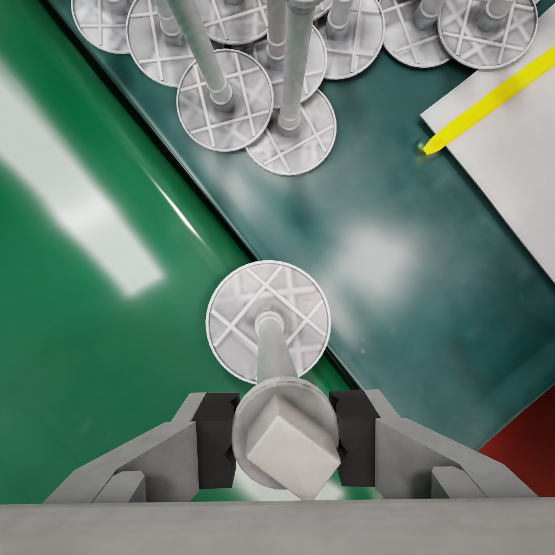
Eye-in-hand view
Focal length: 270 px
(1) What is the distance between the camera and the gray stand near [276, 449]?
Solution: 6.0 centimetres.
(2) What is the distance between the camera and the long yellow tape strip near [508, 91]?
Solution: 27.2 centimetres.
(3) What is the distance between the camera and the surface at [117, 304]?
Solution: 25.2 centimetres.
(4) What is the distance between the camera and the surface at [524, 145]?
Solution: 27.4 centimetres.
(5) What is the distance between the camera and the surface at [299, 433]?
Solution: 6.0 centimetres.
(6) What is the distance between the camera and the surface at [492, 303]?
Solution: 28.2 centimetres.
